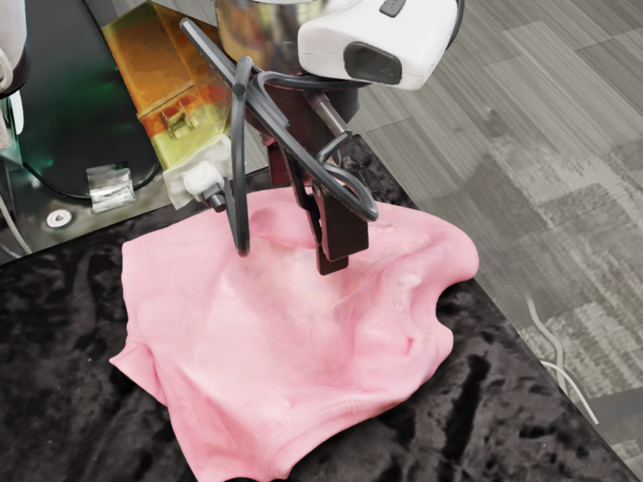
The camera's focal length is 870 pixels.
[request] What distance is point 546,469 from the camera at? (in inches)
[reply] 22.3 inches
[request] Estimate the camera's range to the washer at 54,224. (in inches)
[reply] 30.8 inches
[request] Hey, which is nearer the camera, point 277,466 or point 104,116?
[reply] point 277,466
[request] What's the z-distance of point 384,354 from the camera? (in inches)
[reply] 22.9 inches
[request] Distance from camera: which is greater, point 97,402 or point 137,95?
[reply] point 97,402
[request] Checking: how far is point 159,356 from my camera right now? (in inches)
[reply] 23.3 inches
